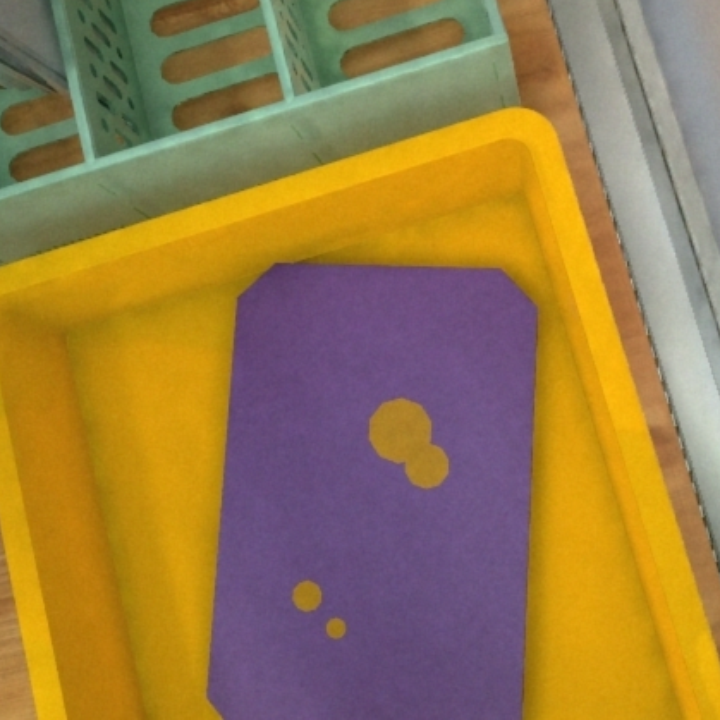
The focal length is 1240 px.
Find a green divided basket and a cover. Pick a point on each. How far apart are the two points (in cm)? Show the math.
Green divided basket: at (93, 198), depth ≈ 50.7 cm
Cover: at (380, 411), depth ≈ 51.9 cm
Difference across the image ≈ 14.7 cm
Depth difference = 51.9 - 50.7 = 1.2 cm
Distance = √(difference across the image² + depth difference²) = √(14.7² + 1.2²) = 14.7 cm
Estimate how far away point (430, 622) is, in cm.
50.2
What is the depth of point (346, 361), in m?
0.53
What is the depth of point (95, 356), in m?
0.56
